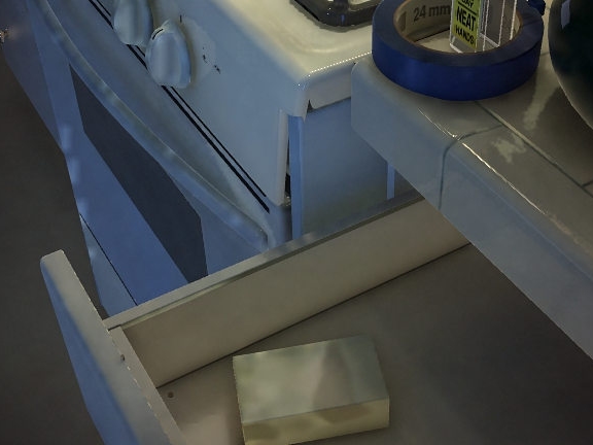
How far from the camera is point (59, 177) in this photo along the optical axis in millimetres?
2041

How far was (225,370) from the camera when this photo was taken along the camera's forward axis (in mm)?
666

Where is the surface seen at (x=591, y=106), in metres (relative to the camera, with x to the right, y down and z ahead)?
(0.161, -0.063, 0.508)

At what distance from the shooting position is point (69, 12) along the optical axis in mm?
1085

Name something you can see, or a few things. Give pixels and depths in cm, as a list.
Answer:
- blue tape roll (419,74): 57.6 cm
- stove knob (173,49): 74.9 cm
- small box (299,399): 60.5 cm

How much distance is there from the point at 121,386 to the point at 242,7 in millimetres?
304

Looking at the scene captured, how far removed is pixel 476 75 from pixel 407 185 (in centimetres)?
15.3

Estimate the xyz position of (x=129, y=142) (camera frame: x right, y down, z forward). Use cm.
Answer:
(-18.5, -8.8, 105.2)

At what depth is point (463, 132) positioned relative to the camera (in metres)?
0.554

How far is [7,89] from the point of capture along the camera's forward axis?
7.542 feet

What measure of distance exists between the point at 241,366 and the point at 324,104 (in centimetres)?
18.3

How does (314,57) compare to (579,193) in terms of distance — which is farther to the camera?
(314,57)

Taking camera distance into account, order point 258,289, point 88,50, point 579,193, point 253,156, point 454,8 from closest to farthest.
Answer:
point 579,193, point 454,8, point 258,289, point 253,156, point 88,50

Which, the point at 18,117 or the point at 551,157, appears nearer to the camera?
the point at 551,157

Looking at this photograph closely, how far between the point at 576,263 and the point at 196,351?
11.26 inches

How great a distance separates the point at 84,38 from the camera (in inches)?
41.88

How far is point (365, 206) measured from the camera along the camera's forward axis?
28.11 inches

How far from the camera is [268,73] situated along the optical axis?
2.108 feet
